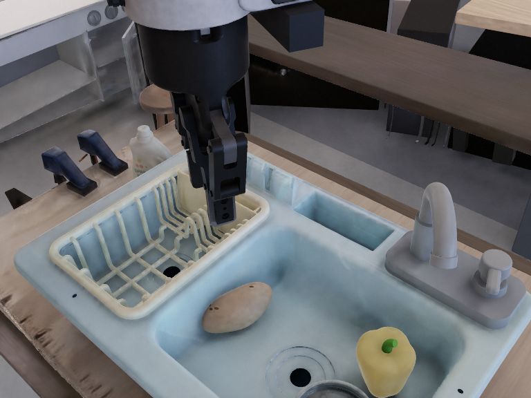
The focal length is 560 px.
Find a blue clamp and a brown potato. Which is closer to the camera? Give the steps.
Blue clamp: at (52, 155), depth ≈ 71.4 cm
Brown potato: at (250, 300), depth ≈ 50.5 cm
Compare the depths: 50.5 < 71.4
Closer to the camera: brown potato
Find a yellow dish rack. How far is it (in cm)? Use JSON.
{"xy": [189, 197], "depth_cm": 60.6}
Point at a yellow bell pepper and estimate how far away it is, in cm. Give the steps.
Location: (384, 347)
Opposite edges: (377, 329), (398, 392)
Span in pixels = √((398 - 377)² + (392 - 329)²) = 66 px
Real span ≈ 5.3 cm
Distance = focal length × real span / span in pixels = 560 × 5.3 / 66 = 45.0 cm
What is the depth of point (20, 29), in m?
1.901
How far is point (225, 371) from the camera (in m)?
0.485
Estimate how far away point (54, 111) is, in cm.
219.9
